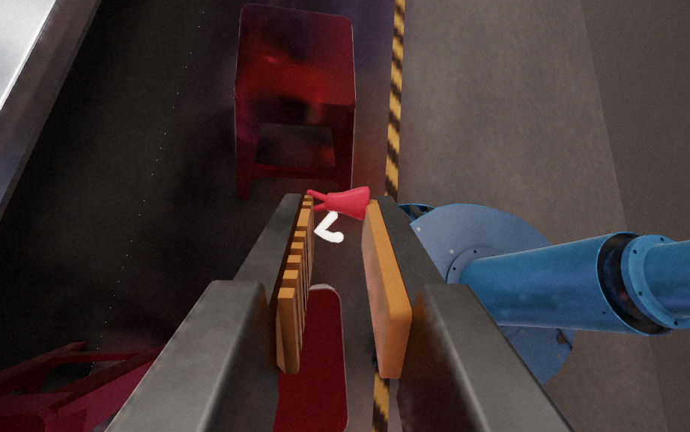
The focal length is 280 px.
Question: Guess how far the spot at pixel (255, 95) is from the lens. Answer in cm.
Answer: 63.3 cm

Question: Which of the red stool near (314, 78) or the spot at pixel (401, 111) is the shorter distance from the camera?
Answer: The red stool near (314, 78)

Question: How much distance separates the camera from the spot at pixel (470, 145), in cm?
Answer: 127.5 cm

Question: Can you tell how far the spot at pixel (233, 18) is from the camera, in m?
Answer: 1.257 m

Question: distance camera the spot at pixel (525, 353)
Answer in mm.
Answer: 758 mm

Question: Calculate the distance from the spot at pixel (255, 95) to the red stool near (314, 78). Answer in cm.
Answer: 14.6 cm

